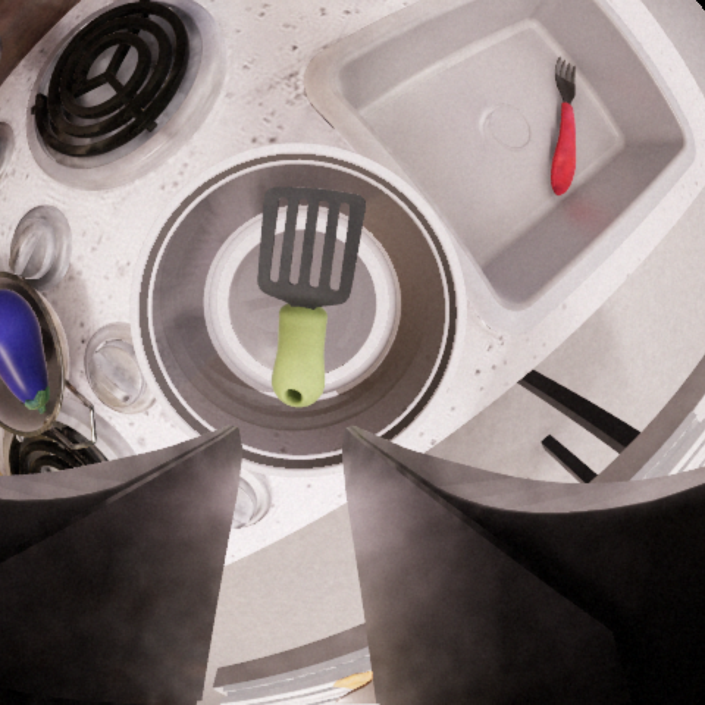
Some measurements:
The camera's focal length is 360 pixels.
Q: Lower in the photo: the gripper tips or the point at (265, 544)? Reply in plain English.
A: The point at (265, 544) is lower in the photo.
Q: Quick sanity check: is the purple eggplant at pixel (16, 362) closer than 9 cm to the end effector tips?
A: Nope
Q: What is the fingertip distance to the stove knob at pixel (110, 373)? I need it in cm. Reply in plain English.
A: Straight-line range from the fingertips to the stove knob at pixel (110, 373): 12.3 cm.
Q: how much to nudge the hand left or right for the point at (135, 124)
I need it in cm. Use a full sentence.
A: Compared with the fingertips, the point at (135, 124) sits off to the side by 8.0 cm left.
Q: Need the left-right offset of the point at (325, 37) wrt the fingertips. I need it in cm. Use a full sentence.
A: Relative to the jaws, the side-to-side position of the point at (325, 37) is 1.6 cm right.
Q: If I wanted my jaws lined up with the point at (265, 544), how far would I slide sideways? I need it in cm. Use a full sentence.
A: Laterally, the point at (265, 544) lies away from the gripper tips by 2.1 cm left.
